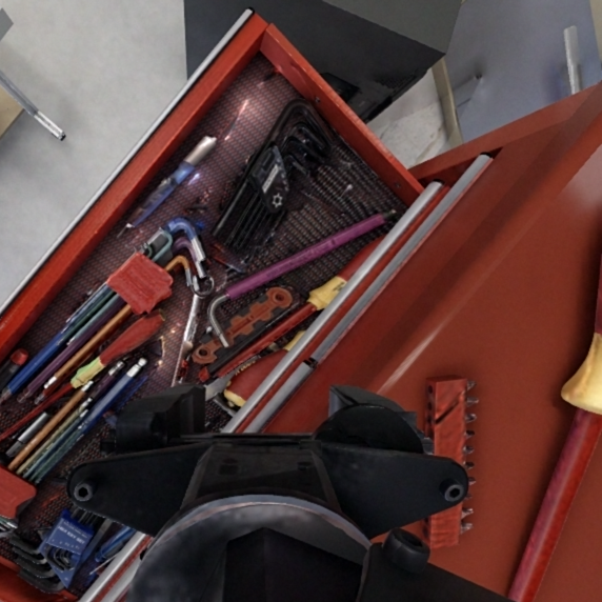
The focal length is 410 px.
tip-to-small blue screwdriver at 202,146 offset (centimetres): left by 5.3, up by 17.3, forward by 19.4
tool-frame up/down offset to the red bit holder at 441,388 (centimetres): up by 0.5
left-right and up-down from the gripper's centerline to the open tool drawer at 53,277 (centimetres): left by 16.5, up by 6.3
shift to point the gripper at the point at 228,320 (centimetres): left by 3.4, up by 2.7
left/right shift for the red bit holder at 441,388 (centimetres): right by 8.0
